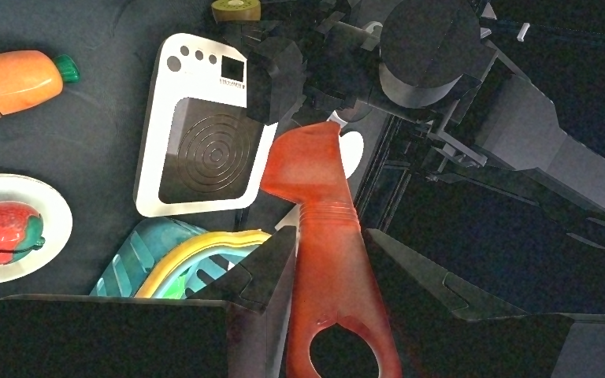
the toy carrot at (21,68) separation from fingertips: 245 mm
